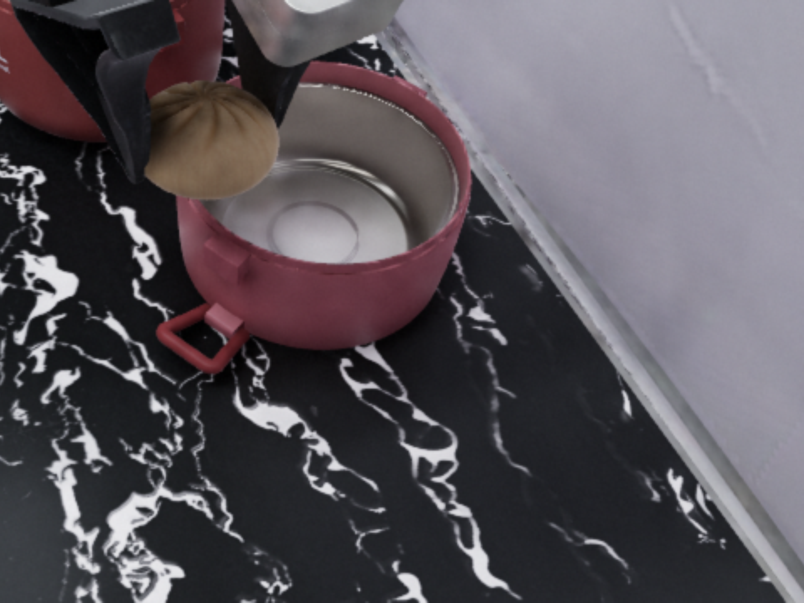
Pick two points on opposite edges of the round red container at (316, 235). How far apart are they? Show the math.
True size: about 18.7 cm
Opposite edges: (189, 363), (442, 110)
Size in the image = sqrt((442 - 189)^2 + (363 - 110)^2) = 358 px
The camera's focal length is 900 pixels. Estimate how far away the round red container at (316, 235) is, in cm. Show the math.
Distance = focal length * true size / size in the image = 900 * 18.7 / 358 = 47.0 cm
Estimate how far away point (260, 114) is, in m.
0.358
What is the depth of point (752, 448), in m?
0.473
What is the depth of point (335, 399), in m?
0.433
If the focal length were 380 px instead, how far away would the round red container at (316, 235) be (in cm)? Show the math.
Distance = focal length * true size / size in the image = 380 * 18.7 / 358 = 19.8 cm
